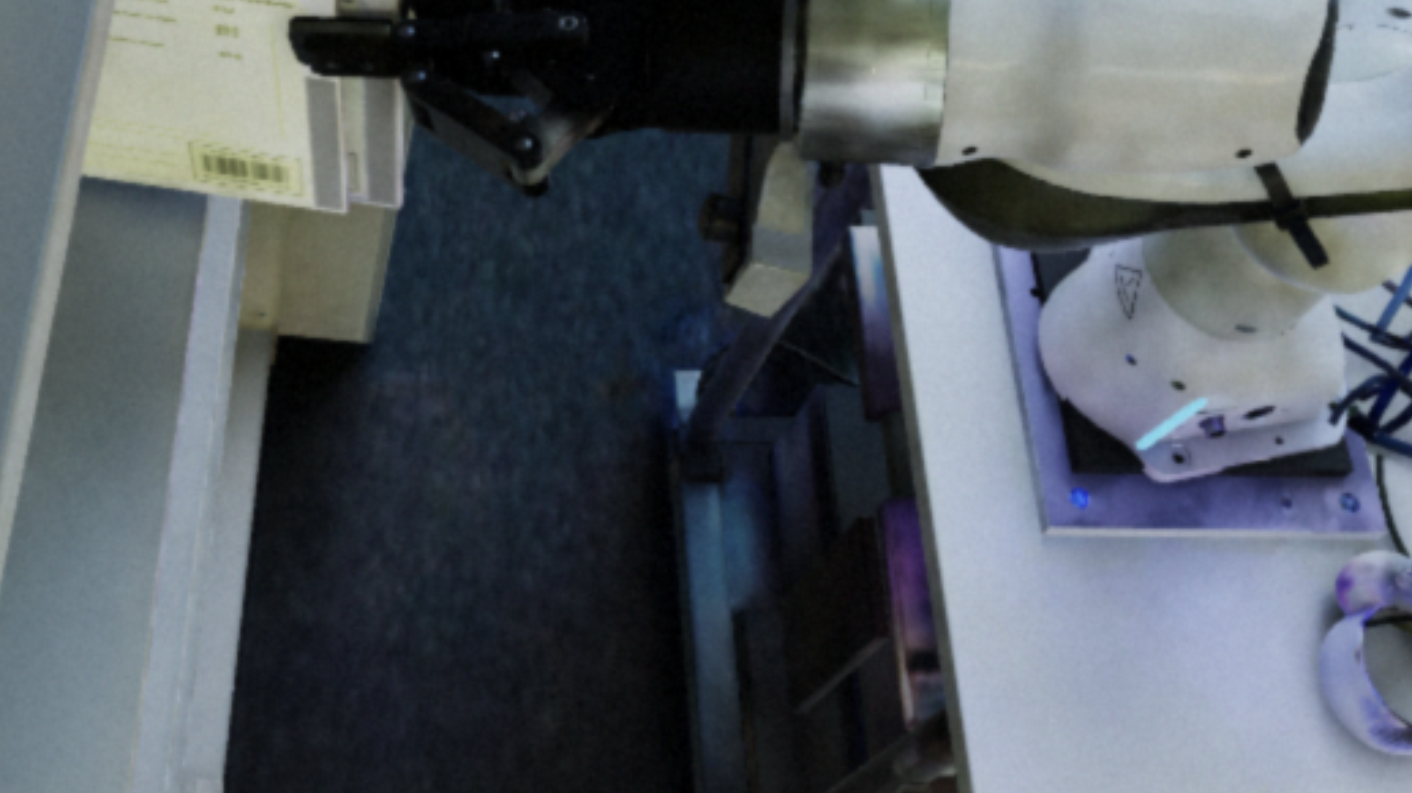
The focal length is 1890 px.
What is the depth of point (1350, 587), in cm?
124.7
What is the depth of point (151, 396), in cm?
73.6
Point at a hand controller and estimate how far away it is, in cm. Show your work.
Pixel: (1372, 592)
Opposite edges: (1384, 550), (1384, 751)
Size in the image = 751 - 550 = 201 px
Real size: about 12.8 cm
Distance = focal length * real size / size in the image = 1890 * 12.8 / 201 = 120.4 cm
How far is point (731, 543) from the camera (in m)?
1.957
